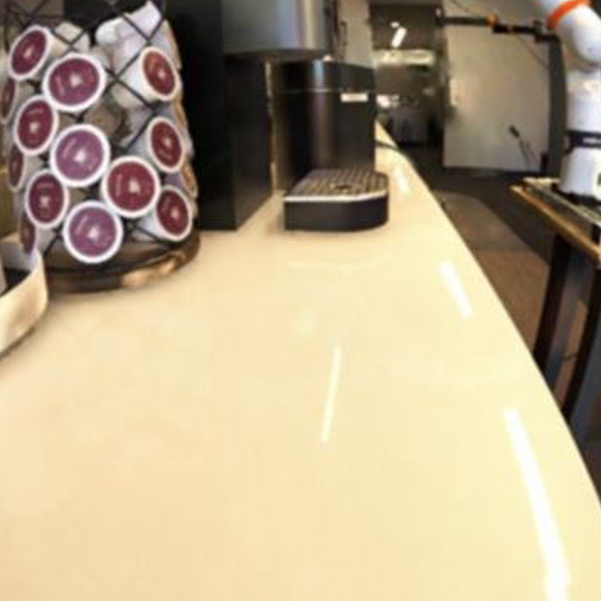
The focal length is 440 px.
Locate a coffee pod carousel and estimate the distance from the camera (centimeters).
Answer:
[106,253], 33.1 centimeters

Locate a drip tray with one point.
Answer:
(342, 207)

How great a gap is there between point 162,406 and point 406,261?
0.878ft

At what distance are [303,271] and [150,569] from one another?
0.950 feet

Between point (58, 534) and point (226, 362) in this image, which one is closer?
point (58, 534)

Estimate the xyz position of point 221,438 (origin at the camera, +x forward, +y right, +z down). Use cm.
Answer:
(19.9, -3.6, 6.6)

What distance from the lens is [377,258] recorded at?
0.413 m

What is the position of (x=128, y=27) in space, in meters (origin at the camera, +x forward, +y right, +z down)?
(0.334, -0.160, -0.256)

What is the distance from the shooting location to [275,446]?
195 millimetres

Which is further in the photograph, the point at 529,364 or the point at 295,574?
the point at 529,364

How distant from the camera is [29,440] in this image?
0.184 meters

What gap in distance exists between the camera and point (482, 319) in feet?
0.972

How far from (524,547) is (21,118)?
16.62 inches

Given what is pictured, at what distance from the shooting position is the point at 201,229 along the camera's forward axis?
0.510m

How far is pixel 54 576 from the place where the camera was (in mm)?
121

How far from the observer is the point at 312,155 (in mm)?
672

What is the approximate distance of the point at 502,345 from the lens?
0.263 m

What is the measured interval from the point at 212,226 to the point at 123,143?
7.00 inches

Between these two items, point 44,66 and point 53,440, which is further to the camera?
point 44,66
